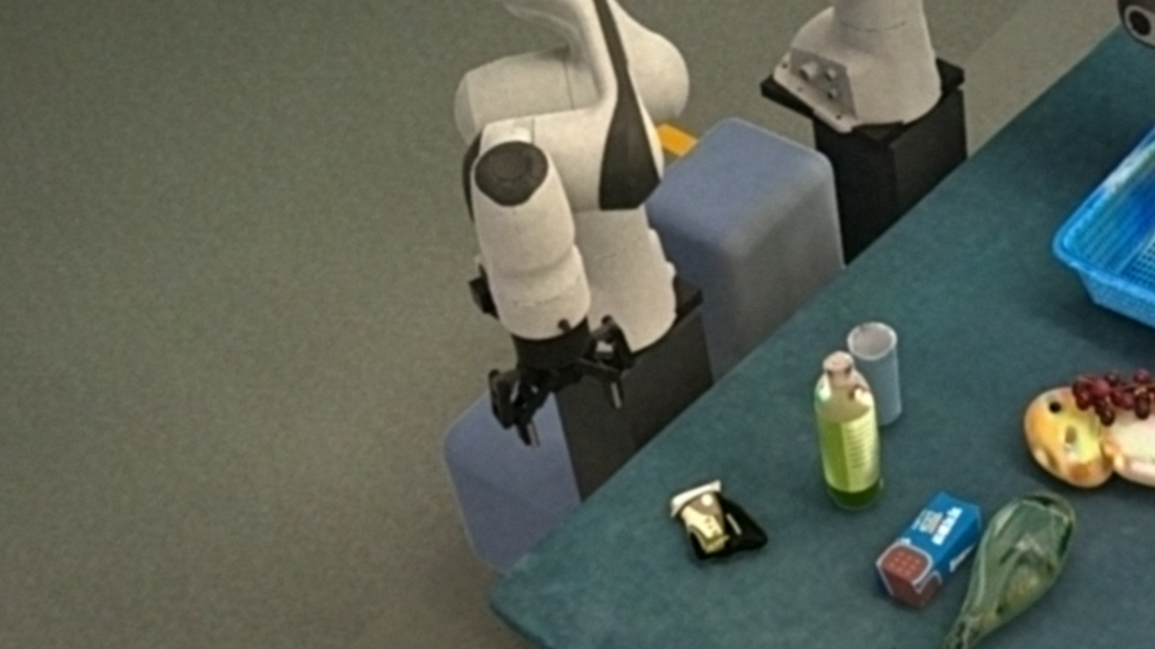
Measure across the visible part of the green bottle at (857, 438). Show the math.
True size ≈ 6.1 cm
Edge pixels: (821, 444), (877, 436)
Size in pixels = √((877 − 821)² + (444 − 436)²) = 57 px
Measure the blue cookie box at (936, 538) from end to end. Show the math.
True size ≈ 12.9 cm
Edge pixels: (890, 593), (968, 503)
Size in pixels = √((968 − 890)² + (593 − 503)²) = 119 px
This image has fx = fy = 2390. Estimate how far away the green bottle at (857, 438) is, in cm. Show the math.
Depth = focal length × true size / size in pixels = 2390 × 6.1 / 57 = 255.8 cm
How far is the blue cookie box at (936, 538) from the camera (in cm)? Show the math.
Depth = focal length × true size / size in pixels = 2390 × 12.9 / 119 = 259.1 cm
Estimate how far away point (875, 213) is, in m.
3.134
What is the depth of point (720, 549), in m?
2.572
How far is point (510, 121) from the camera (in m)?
2.241
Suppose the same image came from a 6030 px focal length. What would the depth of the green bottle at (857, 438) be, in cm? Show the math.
Depth = focal length × true size / size in pixels = 6030 × 6.1 / 57 = 645.3 cm
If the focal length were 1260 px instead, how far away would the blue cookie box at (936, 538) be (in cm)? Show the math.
Depth = focal length × true size / size in pixels = 1260 × 12.9 / 119 = 136.6 cm
